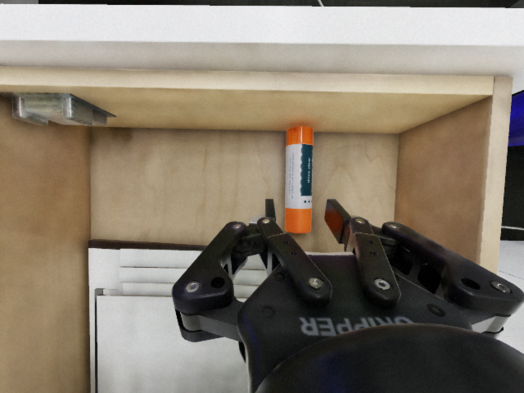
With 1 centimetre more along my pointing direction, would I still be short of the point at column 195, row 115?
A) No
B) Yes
B
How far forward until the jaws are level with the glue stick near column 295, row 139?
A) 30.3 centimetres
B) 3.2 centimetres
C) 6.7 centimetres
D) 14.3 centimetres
B
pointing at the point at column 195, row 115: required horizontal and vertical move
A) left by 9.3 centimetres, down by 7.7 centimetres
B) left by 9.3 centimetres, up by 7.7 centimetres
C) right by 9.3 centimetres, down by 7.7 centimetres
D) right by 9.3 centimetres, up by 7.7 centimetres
B
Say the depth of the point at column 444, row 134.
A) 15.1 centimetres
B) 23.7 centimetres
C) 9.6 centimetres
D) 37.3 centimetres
A
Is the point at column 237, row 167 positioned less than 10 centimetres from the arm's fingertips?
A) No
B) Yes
B
